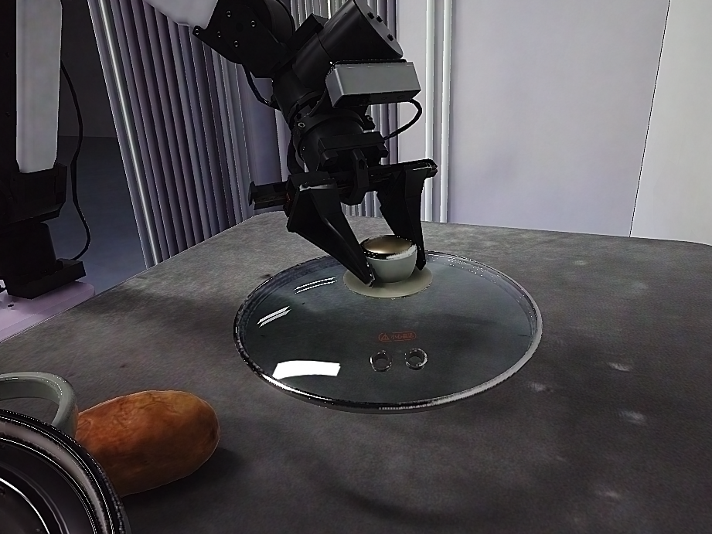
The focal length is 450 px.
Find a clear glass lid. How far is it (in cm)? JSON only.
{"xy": [461, 307], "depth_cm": 32.4}
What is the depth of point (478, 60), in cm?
130.2
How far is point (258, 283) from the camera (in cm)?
56.6
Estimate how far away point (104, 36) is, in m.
1.63
